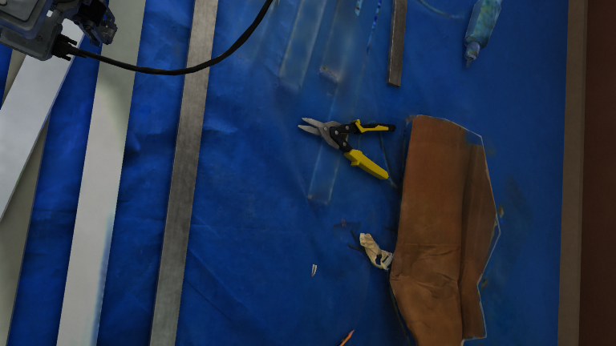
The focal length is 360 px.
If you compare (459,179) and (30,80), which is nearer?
(30,80)

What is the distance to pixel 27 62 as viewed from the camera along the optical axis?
1.529 feet

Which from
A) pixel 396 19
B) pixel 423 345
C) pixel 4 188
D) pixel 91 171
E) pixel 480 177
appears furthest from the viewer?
pixel 480 177

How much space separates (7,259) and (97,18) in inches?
12.79

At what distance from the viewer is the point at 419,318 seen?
77.0cm

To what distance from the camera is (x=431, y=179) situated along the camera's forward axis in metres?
0.84

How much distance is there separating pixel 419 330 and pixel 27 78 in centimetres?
81.0

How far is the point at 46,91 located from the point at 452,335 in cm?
88.6

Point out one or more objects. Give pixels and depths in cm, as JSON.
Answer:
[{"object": "crumpled cream masking tape", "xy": [377, 255], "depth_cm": 80.0}, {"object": "long grey metal bar", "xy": [196, 105], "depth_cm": 59.6}, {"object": "pale metal bar", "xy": [107, 102], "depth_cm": 52.4}, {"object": "brown cardboard sheet", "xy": [454, 220], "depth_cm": 86.4}]

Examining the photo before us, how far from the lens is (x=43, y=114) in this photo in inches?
18.58

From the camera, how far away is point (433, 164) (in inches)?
33.14

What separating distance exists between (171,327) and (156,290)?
63 millimetres

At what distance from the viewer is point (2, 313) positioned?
0.45 meters

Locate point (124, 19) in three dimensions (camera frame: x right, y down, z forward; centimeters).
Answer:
(-27.5, -23.0, 53.9)

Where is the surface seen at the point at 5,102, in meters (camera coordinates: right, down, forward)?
(-0.382, -0.089, 0.454)

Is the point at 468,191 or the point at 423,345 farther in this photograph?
the point at 468,191

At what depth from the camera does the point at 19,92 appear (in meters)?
0.46

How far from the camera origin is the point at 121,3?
538 mm
